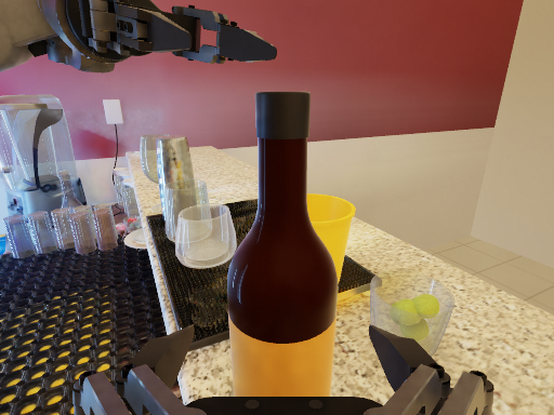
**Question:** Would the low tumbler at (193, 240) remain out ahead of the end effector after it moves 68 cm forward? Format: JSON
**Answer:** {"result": false}

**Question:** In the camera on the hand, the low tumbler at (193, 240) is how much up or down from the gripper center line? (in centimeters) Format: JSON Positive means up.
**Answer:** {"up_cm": 0.9}

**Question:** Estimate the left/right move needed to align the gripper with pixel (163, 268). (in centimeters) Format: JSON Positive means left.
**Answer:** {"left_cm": 19.2}

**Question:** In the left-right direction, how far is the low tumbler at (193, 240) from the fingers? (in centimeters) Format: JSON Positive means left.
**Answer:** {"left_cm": 13.2}

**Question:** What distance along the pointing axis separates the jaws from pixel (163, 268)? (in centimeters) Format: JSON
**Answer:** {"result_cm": 32.4}

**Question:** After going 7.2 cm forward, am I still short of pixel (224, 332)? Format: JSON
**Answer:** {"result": true}

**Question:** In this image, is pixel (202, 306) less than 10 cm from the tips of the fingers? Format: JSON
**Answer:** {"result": false}

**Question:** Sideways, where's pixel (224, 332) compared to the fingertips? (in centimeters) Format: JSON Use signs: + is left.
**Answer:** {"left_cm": 6.4}

